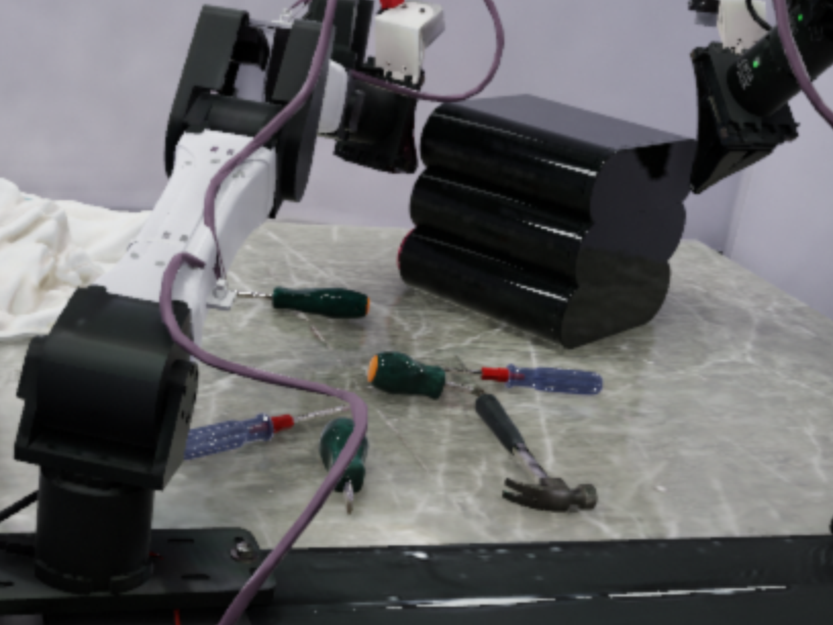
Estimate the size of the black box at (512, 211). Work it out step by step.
True size ≈ 26.1 cm
Opposite edges: (414, 185), (672, 255)
Apparent size = √((672 − 414)² + (255 − 185)²) = 267 px
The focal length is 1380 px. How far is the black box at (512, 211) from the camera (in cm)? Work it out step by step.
Depth = focal length × true size / apparent size = 1380 × 26.1 / 267 = 134.9 cm
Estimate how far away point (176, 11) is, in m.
1.428
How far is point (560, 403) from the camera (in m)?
1.145
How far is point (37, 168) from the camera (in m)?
1.473
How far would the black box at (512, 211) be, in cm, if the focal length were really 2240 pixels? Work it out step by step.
Depth = focal length × true size / apparent size = 2240 × 26.1 / 267 = 219.0 cm
